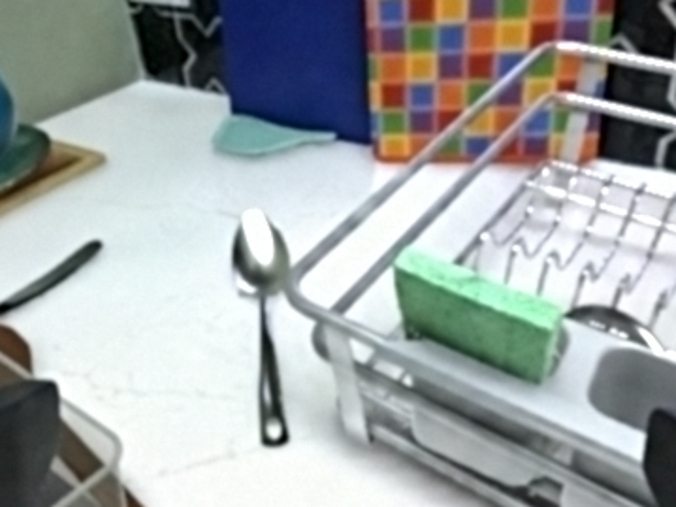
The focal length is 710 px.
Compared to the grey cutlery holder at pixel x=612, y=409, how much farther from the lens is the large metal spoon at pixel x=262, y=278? 9.5 in
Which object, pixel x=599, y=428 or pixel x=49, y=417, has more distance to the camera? pixel x=599, y=428
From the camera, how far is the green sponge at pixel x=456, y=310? 11.4 in
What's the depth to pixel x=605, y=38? 26.6 in
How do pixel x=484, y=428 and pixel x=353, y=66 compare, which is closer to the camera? pixel x=484, y=428
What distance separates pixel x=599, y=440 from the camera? 11.2 in
